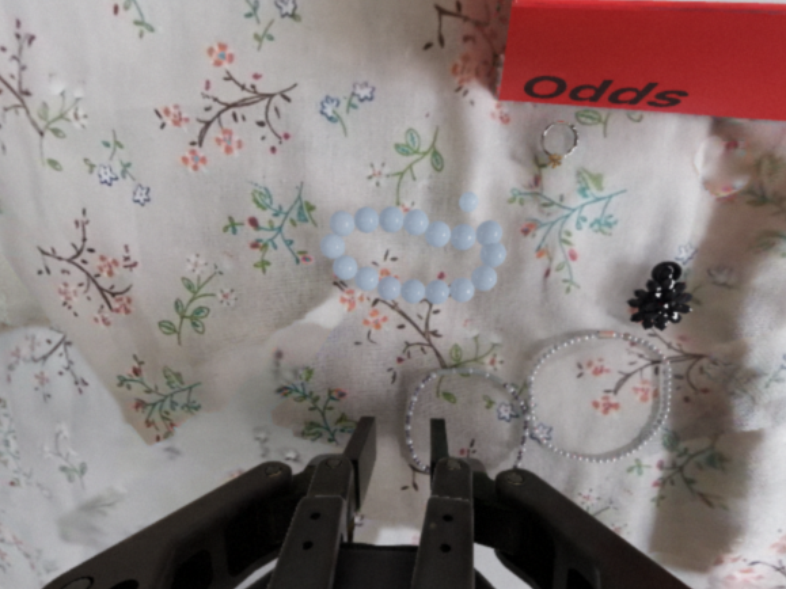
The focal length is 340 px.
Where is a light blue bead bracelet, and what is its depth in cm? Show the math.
Position in the image: (342, 268)
Endpoints: (320, 242), (492, 267)
Apparent size = √((492 − 320)² + (267 − 242)²) = 174 px
Physical size ≈ 7.6 cm
Distance from the camera = focal length × physical size ÷ apparent size = 340 × 7.6 ÷ 174 = 14.9 cm
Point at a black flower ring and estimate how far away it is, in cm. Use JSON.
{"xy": [660, 301], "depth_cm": 14.4}
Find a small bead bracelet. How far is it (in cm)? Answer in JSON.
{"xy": [597, 335], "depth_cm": 15.2}
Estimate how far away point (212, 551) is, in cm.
9.0
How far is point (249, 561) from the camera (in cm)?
10.2
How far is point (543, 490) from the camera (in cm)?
9.8
